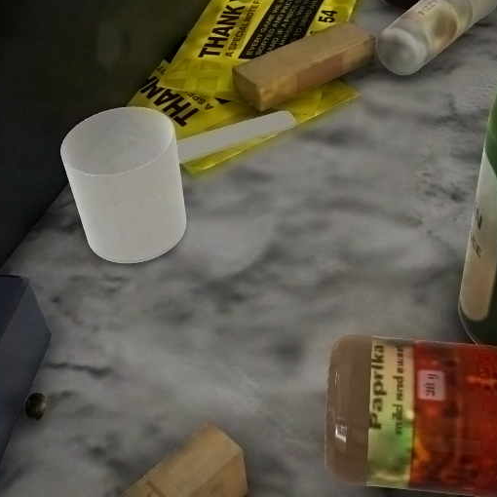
How wide is the paprika spice jar located at (411, 425), for grasping purposes in mm? Answer in JSON.
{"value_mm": 42}

Depth of the small white tube located at (462, 7) from the viewer in mm? Answer in JSON.
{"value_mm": 422}

What's the depth to the paprika spice jar located at (411, 425) in mm? Answer in JSON.
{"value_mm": 222}

